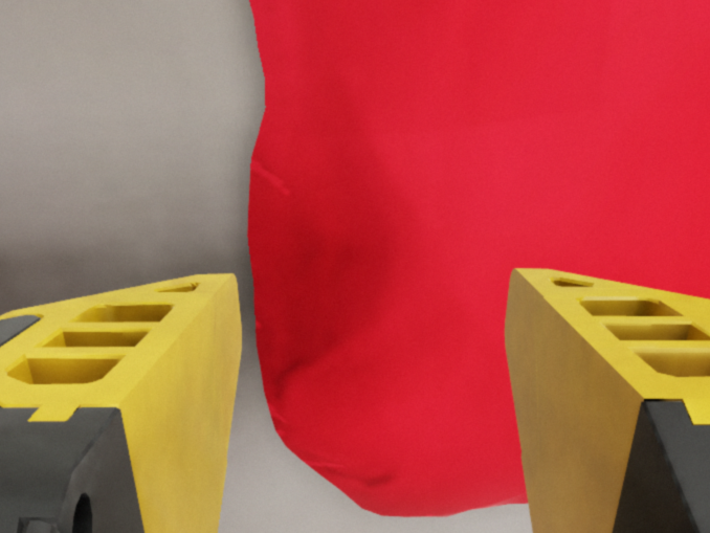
### distance from camera to pixel (308, 220)? Answer in cm. No need to be exact.
18cm.

### camera to pixel (73, 244) distance pls
Answer in cm. No need to be exact.
18cm.

### what depth is pixel (322, 54) at
Answer in cm. No need to be exact.
15cm.

### depth of pixel (553, 105)
Answer in cm. No need to be exact.
16cm.

### What's the distance to pixel (391, 384) from the camera position? Answer in cm. No need to be exact.
20cm.

### In the actual world, pixel (108, 134) is how far from pixel (599, 59)? Answer in cm. No need to be exact.
9cm.

### distance from camera to pixel (599, 59)? Answer in cm. No need to be exact.
16cm.

